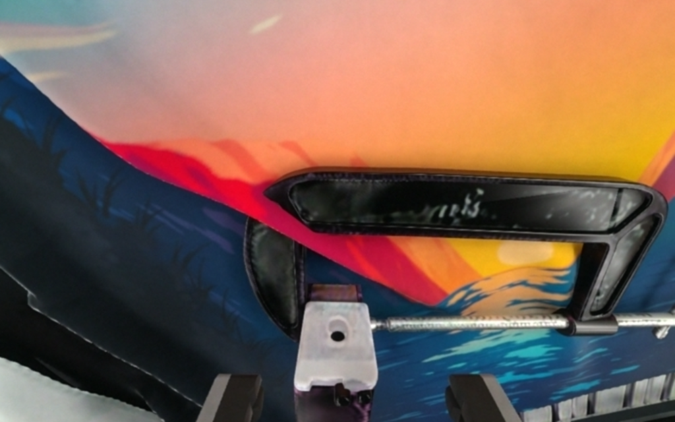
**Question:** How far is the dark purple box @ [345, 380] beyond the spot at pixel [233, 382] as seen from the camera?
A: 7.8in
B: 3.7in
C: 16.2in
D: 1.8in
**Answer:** D

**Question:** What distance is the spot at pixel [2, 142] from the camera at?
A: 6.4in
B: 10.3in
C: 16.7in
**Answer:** A

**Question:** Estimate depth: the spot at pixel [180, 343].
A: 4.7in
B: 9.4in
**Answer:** B

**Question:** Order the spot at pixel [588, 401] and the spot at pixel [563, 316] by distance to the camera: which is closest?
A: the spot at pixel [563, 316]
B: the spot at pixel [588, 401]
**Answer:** A

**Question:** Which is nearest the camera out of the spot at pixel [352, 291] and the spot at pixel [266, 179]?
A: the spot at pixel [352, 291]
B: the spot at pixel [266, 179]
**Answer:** B

